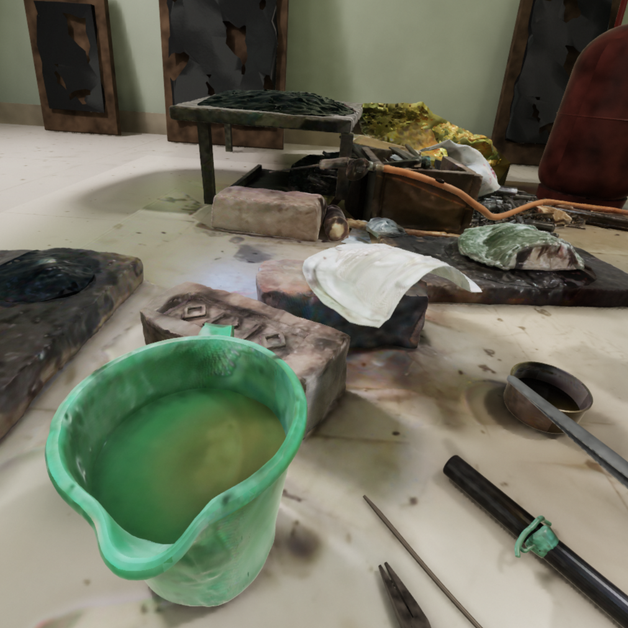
(1) How far into the scene is the black tube at <464, 477>, counting from the camera? Measure in cm. Digits only.
Solution: 34.7
(2) Give the depth of the white mold shell at <333, 271> relative to the camera. Measure in cm. Digits only.
Solution: 53.4
(3) Need to know the nearer one: pixel <293, 623> or the brick at <294, 223>.
Solution: pixel <293, 623>
(4) Check if pixel <381, 391> is closer to camera than pixel <617, 532>.
Solution: no
(5) Tell me the distance from the camera to pixel <331, 227>. Measure in cm. Digits only.
Solution: 87.6
(6) Say the depth of pixel <569, 489>. Measure in cm. Digits only.
Solution: 36.6
